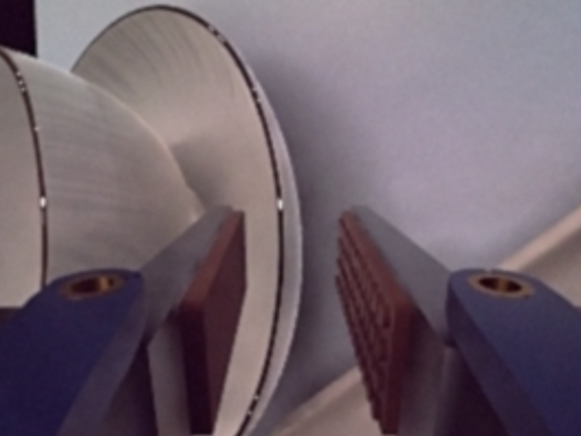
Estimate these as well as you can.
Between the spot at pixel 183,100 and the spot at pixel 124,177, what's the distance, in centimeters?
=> approx. 7.9 cm
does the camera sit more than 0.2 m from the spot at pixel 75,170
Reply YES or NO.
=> NO
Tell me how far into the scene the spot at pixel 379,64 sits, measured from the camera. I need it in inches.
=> approx. 5.4 in
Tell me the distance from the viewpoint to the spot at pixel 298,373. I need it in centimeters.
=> approx. 14.6 cm
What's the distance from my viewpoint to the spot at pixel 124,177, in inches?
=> approx. 4.3 in
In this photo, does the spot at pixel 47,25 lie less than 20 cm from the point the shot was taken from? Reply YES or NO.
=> NO
